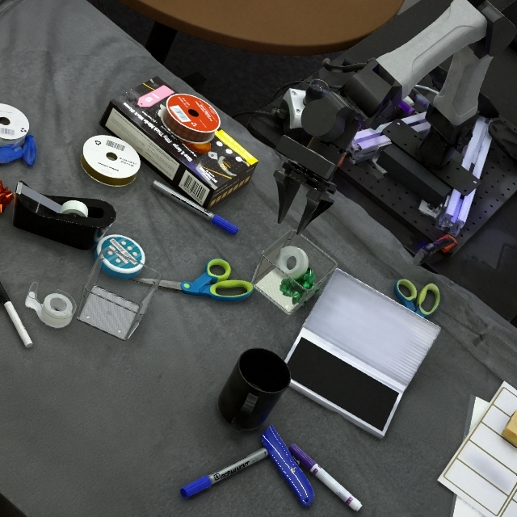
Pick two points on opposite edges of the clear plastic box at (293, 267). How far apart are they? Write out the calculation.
Real size ≈ 11.9 cm
Edge pixels: (268, 299), (313, 243)
Size in the image = √((313 - 268)² + (299 - 243)²) = 72 px
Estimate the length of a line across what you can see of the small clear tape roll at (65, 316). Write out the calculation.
Real size ≈ 7.5 cm
Edge pixels: (25, 297), (73, 314)
Size in the image = √((73 - 25)² + (314 - 297)²) = 51 px
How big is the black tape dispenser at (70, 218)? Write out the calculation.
Real size ≈ 14.8 cm
Edge pixels: (13, 205), (108, 228)
Size in the image = √((108 - 13)² + (228 - 205)²) = 98 px
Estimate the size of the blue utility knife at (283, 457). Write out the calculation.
Real size ≈ 13.0 cm
Edge pixels: (265, 430), (312, 500)
Size in the image = √((312 - 265)² + (500 - 430)²) = 84 px
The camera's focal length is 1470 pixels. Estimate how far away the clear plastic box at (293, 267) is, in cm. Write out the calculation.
Distance from the camera = focal length × real size / size in the image = 1470 × 11.9 / 72 = 243.0 cm
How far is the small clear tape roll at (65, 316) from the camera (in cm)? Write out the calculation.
Distance from the camera = focal length × real size / size in the image = 1470 × 7.5 / 51 = 216.2 cm
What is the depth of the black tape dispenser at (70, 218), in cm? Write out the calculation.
Distance from the camera = focal length × real size / size in the image = 1470 × 14.8 / 98 = 222.0 cm
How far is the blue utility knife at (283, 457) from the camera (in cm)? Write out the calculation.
Distance from the camera = focal length × real size / size in the image = 1470 × 13.0 / 84 = 227.5 cm
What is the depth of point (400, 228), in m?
2.639
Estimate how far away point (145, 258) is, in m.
2.356
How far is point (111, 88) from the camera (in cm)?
260.6
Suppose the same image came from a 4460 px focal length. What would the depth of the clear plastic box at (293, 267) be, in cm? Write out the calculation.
Distance from the camera = focal length × real size / size in the image = 4460 × 11.9 / 72 = 737.1 cm
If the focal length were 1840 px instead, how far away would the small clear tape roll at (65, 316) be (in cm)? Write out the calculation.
Distance from the camera = focal length × real size / size in the image = 1840 × 7.5 / 51 = 270.6 cm
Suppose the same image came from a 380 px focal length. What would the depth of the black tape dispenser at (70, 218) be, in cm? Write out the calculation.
Distance from the camera = focal length × real size / size in the image = 380 × 14.8 / 98 = 57.4 cm
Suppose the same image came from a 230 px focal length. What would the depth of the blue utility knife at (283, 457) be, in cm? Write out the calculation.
Distance from the camera = focal length × real size / size in the image = 230 × 13.0 / 84 = 35.6 cm
